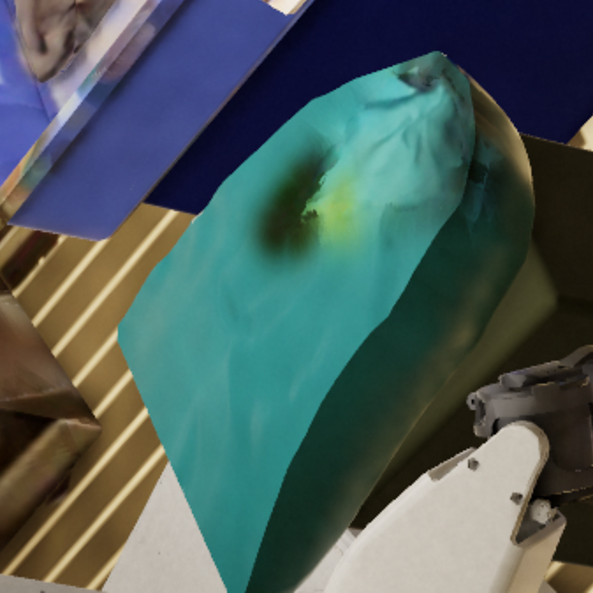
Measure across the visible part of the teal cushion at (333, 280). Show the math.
True size ≈ 36.1 cm
Endpoints: (183, 493), (475, 81)
Size in the image = sqrt((475 - 183)^2 + (493 - 81)^2) = 505 px
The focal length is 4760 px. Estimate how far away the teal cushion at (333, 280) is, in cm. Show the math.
Distance from the camera = focal length * true size / size in the image = 4760 * 36.1 / 505 = 340.3 cm
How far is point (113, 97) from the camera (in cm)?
349.6
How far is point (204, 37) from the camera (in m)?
3.482
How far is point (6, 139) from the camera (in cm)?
364.6
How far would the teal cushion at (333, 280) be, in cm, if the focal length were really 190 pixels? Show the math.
Distance from the camera = focal length * true size / size in the image = 190 * 36.1 / 505 = 13.6 cm
